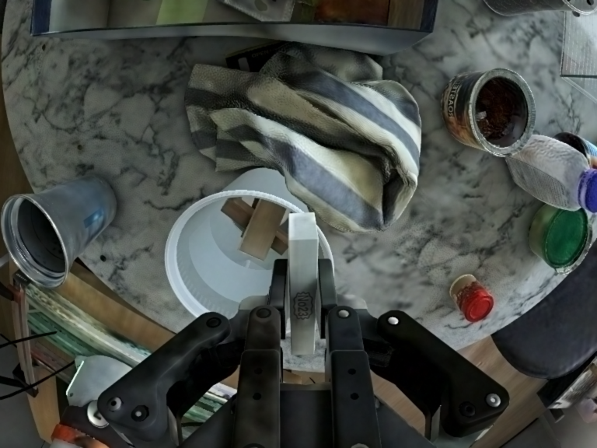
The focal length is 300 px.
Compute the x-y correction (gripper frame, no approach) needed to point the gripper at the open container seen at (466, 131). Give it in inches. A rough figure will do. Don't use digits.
six inches right and two inches up
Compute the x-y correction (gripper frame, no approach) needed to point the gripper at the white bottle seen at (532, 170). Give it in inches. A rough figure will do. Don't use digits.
ten inches right and one inch up
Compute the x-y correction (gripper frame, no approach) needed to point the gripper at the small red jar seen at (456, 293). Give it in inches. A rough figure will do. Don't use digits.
eight inches right and six inches down
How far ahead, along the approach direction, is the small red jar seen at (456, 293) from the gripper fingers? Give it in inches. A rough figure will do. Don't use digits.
six inches
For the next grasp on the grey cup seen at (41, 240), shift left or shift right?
left
